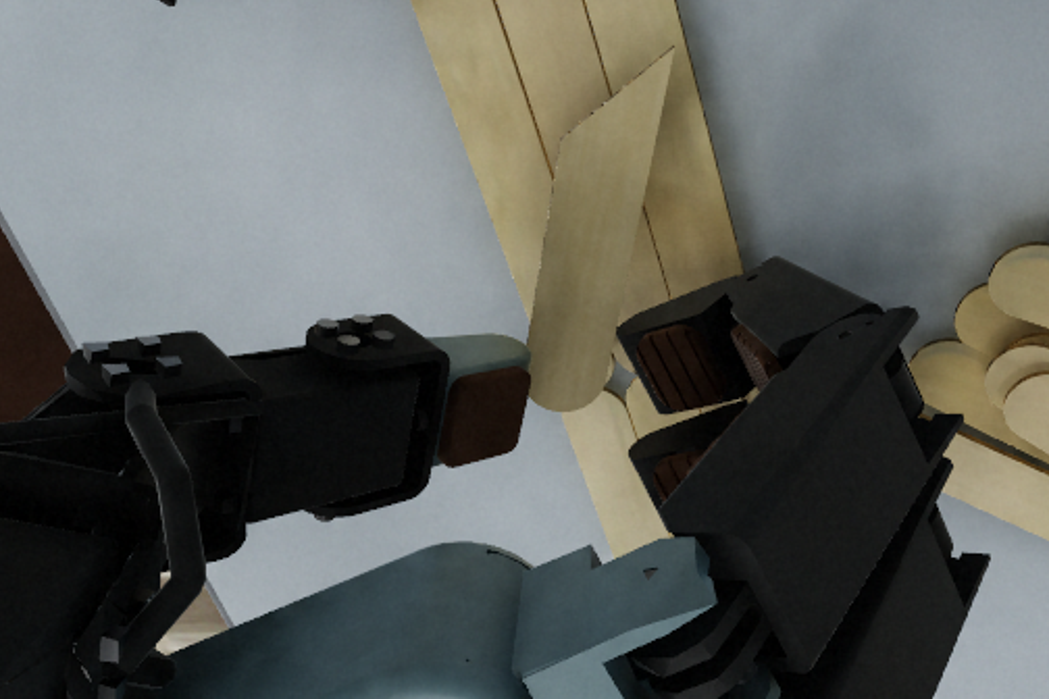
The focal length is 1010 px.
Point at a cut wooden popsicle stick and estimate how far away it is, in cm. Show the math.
Pixel: (587, 300)
Endpoints: (547, 215), (636, 233)
Span in the image = sqrt((636 - 547)**2 + (233 - 215)**2) = 91 px
True span ~ 1.8 cm
Depth = focal length * true span / span in the image = 1010 * 1.8 / 91 = 20.0 cm
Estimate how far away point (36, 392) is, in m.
0.510
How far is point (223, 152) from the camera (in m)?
0.238
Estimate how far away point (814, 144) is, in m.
0.202
